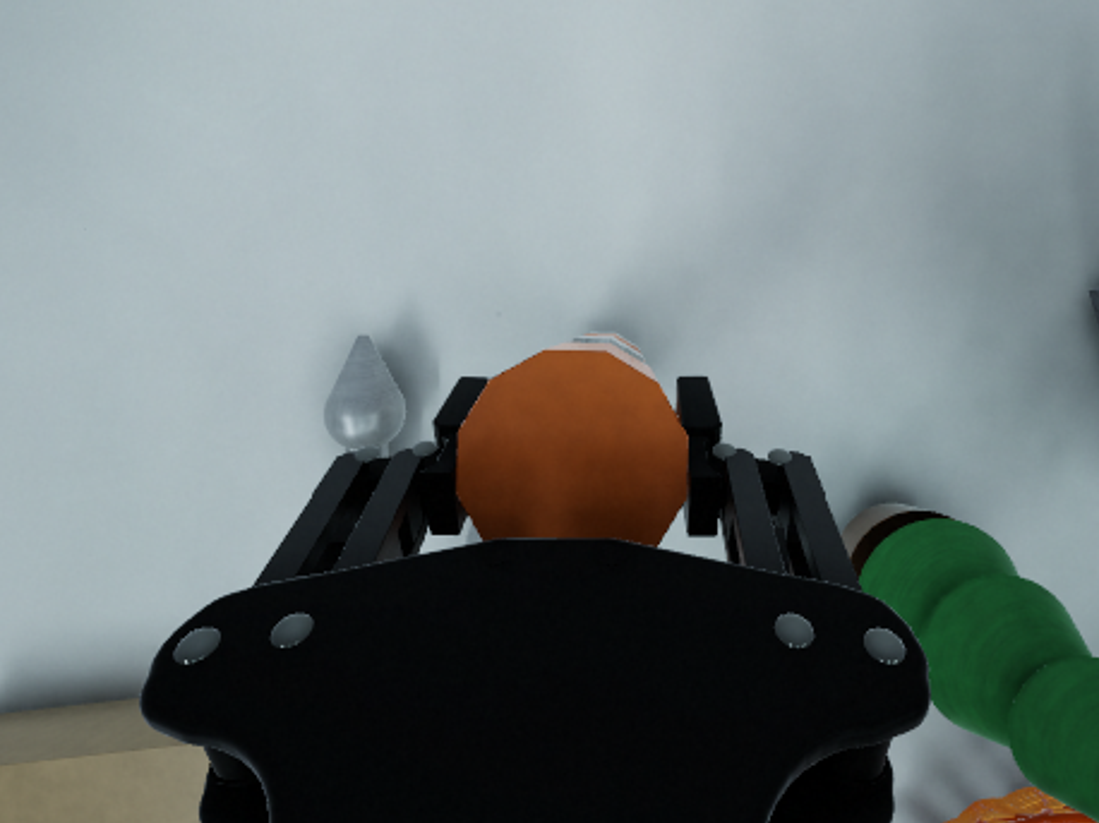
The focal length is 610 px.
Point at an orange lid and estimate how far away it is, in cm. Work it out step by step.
Location: (579, 425)
Endpoints: (458, 440), (688, 446)
Apparent size = sqrt((688 - 458)^2 + (446 - 440)^2) = 230 px
True size: about 4.2 cm
Distance from the camera = focal length * true size / apparent size = 610 * 4.2 / 230 = 11.1 cm
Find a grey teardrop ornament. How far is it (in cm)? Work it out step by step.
Location: (370, 421)
Endpoints: (336, 383), (405, 416)
Apparent size = sqrt((405 - 336)^2 + (416 - 383)^2) = 76 px
True size: about 3.1 cm
Distance from the camera = focal length * true size / apparent size = 610 * 3.1 / 76 = 24.9 cm
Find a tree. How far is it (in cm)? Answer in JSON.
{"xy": [994, 663], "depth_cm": 17.8}
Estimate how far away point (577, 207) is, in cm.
28.1
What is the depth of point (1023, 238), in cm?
28.2
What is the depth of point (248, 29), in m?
0.28
